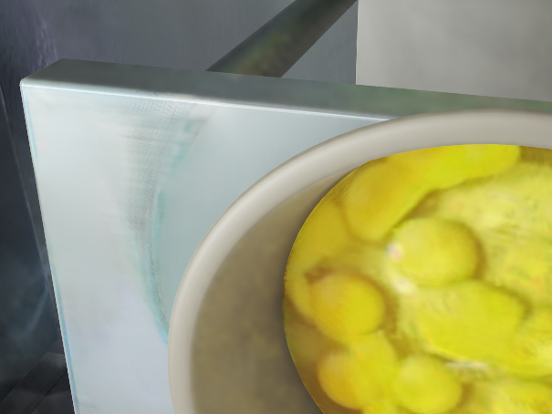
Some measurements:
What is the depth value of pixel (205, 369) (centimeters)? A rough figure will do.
~32 cm
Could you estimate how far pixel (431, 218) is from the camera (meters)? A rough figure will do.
~0.32 m
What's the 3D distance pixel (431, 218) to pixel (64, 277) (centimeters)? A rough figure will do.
~21 cm
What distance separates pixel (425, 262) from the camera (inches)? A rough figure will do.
~13 in
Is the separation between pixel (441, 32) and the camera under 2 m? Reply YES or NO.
YES
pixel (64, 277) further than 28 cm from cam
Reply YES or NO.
YES
